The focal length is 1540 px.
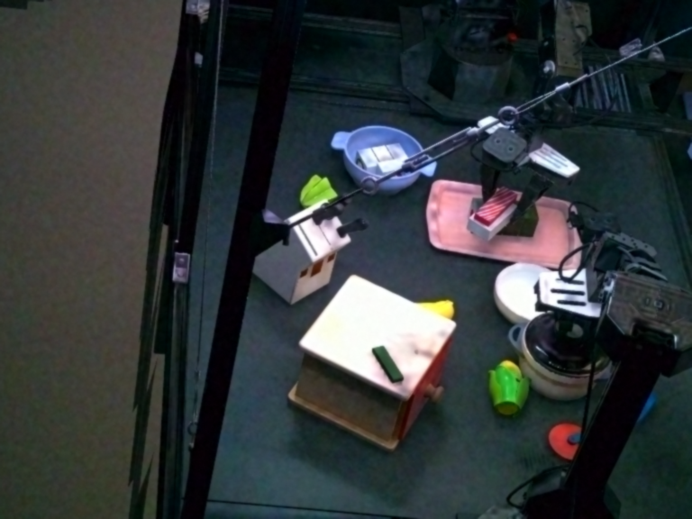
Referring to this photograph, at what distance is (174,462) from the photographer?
182.7cm

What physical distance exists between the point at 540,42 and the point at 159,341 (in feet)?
3.831

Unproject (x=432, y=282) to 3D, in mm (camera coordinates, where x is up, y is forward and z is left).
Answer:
(-32, 2141, -119)

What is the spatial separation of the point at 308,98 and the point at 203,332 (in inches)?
21.08

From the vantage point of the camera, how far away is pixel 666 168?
2418mm

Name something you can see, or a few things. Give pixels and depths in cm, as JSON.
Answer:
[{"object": "toy corn cob", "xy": [501, 386], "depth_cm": 197.4}, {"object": "toy pot", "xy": [553, 390], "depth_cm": 199.9}, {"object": "toy paring knife", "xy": [344, 230], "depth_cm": 199.9}, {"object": "box", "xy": [359, 404], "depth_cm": 188.9}]

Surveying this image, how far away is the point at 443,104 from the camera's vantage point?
2.388 meters

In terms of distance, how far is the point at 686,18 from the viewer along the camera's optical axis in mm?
2597

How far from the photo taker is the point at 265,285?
2.082 m

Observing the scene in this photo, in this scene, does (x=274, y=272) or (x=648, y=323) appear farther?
(x=274, y=272)

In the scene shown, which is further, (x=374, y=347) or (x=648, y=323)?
(x=374, y=347)

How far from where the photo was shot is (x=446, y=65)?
2373mm

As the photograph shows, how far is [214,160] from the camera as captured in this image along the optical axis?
7.370ft

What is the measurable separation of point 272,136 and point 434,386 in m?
0.868

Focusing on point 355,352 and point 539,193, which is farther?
point 539,193

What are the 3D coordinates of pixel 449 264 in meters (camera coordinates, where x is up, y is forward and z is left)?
(-0.007, 2.173, -0.145)

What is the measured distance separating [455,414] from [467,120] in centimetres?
57.9

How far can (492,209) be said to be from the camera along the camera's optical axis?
2127 mm
